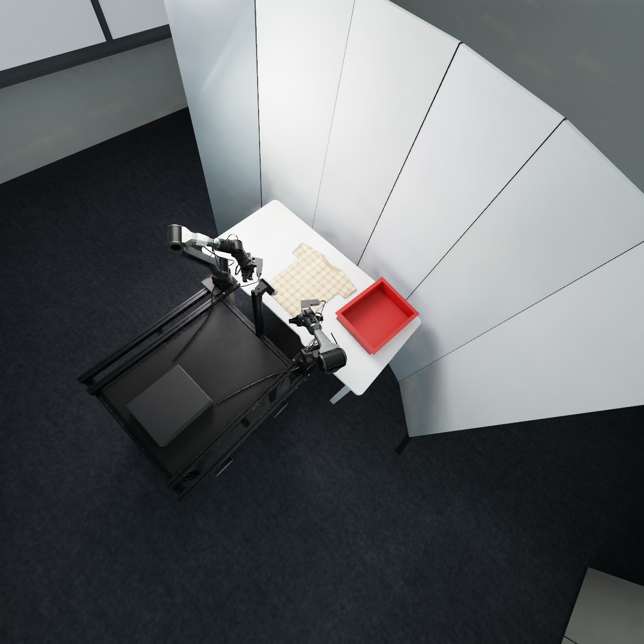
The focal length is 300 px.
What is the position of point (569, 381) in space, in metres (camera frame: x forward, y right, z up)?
(1.034, 0.839, -0.201)

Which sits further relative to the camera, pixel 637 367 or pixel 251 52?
pixel 251 52

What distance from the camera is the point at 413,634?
178.6 cm

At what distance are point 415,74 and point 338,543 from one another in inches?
95.94

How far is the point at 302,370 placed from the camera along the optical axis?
149.9 centimetres

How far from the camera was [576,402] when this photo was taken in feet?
3.32

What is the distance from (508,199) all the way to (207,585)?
243.5 cm

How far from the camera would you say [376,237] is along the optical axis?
5.918ft

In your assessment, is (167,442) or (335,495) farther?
(335,495)

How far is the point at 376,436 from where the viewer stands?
7.229ft

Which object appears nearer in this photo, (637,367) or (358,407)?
(637,367)

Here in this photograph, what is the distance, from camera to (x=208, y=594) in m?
1.72

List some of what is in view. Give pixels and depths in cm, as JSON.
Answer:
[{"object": "tub", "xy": [375, 314], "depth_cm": 173.7}]

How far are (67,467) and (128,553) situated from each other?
2.070ft

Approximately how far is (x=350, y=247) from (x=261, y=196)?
2.330ft

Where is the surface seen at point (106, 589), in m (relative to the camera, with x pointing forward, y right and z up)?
(1.658, -1.171, -1.456)

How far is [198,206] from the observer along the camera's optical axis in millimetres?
2774

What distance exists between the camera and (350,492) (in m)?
2.03
